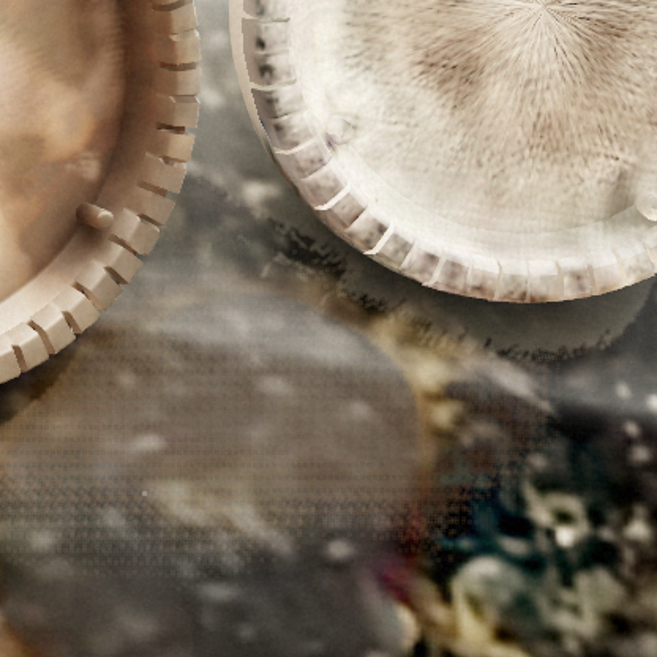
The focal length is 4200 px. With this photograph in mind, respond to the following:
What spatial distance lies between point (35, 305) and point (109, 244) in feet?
0.042

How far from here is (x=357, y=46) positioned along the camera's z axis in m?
0.574

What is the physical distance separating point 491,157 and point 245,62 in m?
0.038

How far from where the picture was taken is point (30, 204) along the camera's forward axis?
1.809ft

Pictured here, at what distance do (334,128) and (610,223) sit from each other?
1.72 inches

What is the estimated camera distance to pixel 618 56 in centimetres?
58.0

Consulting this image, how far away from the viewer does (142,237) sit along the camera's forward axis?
0.554m

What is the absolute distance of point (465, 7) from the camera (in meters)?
0.574

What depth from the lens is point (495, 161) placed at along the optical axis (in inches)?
22.91

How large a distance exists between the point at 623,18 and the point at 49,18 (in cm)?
8.3

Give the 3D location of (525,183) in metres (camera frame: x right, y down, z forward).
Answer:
(0.027, -0.020, 0.584)

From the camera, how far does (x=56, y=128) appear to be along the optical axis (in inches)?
21.68

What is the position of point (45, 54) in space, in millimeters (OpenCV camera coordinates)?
(-37, -36, 547)

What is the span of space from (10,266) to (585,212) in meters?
0.085

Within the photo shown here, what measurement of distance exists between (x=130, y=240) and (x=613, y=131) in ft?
0.243

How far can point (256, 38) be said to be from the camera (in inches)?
22.24

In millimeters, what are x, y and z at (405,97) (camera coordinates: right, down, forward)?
(11, -32, 576)

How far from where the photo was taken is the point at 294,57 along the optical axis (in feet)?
1.869
